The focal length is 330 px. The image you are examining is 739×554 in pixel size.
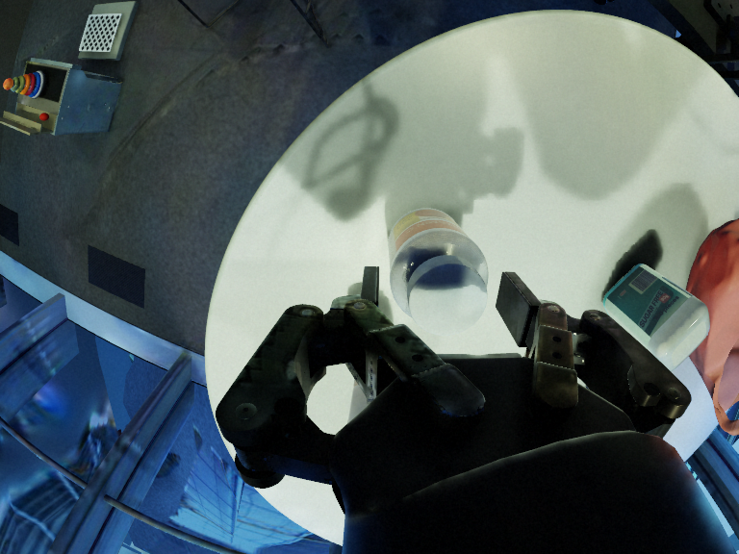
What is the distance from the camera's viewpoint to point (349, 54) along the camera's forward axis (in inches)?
41.93

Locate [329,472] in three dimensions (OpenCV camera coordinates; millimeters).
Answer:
(-9, 46, 68)

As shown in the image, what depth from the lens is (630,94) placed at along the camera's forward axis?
0.615 ft

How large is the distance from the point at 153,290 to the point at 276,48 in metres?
1.260

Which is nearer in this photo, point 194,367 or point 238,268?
point 238,268

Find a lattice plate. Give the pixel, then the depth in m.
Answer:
(108, 25), 0.882 m

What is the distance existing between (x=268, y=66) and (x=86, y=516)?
176.8 cm

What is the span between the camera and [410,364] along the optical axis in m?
0.083

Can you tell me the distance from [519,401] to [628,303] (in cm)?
23.1

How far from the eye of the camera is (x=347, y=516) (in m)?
0.053

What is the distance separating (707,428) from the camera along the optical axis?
36.2cm

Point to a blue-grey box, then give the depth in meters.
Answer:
(63, 92), 0.746 meters

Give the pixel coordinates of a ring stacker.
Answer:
(38, 93)

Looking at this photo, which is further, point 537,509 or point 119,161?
point 119,161

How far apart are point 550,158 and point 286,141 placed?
116.4 cm

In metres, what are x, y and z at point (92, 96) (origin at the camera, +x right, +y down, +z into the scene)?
(-1.163, -0.759, 0.915)

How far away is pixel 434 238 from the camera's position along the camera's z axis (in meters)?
0.169

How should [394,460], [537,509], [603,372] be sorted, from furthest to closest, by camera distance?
[603,372], [394,460], [537,509]

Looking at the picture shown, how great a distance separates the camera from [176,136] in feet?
3.830

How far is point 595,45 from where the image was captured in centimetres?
17.5
